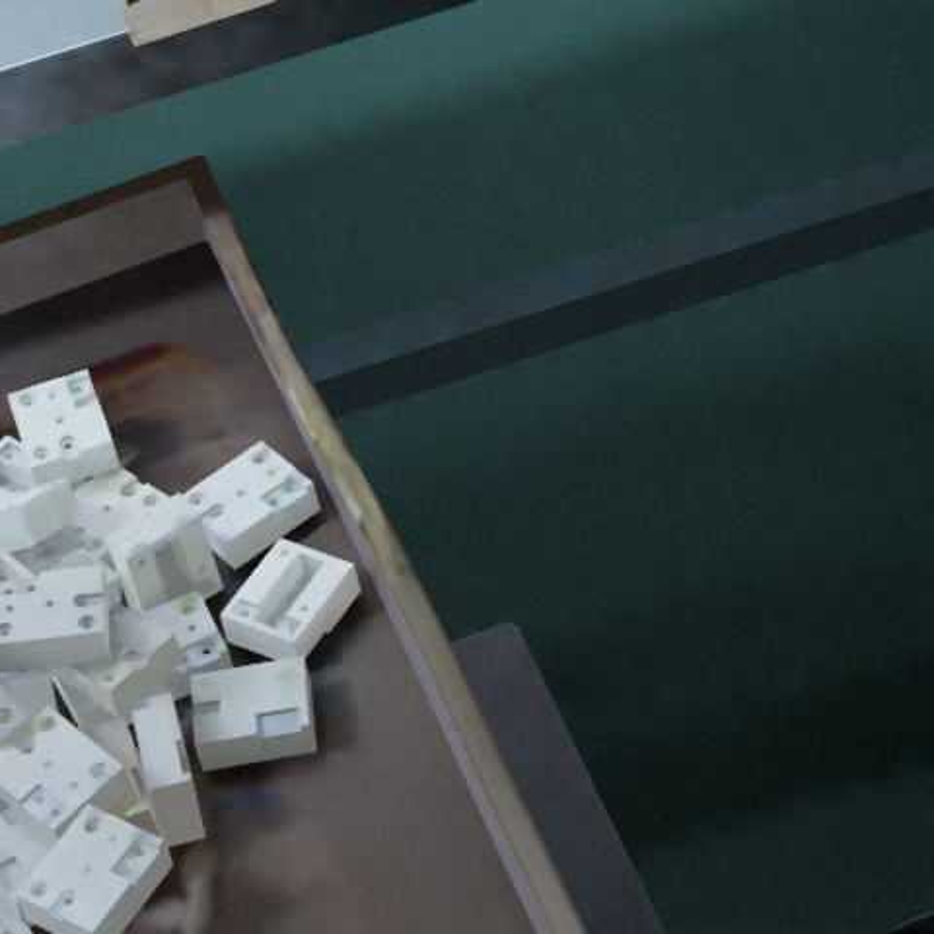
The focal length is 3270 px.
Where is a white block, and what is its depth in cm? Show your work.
Location: (263, 606)
Edge pixels: (252, 651), (328, 554)
Size in pixels = sqrt((328 - 252)^2 + (651 - 554)^2) = 123 px
Actual size: about 3.8 cm
Distance from the camera = focal length * actual size / size in pixels = 3270 * 3.8 / 123 = 101.0 cm
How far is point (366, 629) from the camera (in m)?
0.996
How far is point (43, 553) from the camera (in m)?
1.010
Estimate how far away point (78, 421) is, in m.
1.041
